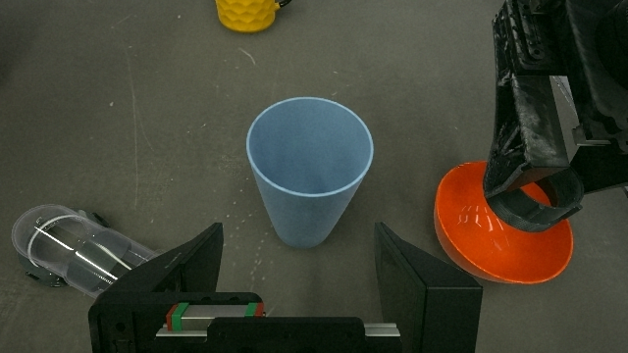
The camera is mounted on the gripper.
Between the dark grey pipe ring @ (x=515, y=210) and the blue cup @ (x=315, y=144), the one more in the foreground is the dark grey pipe ring.
The camera depth at the point at (x=20, y=274) is 28.2 cm.
The picture puts the point at (x=285, y=98) at a depth of 42.0 cm.
Comparing the point at (x=60, y=351) with the point at (x=374, y=94), the object at greater depth is the point at (x=374, y=94).
The estimated depth of the point at (x=485, y=97) from the camera is 44.8 cm.
Given the point at (x=188, y=167) and the point at (x=214, y=269), the farther one from the lens is the point at (x=188, y=167).
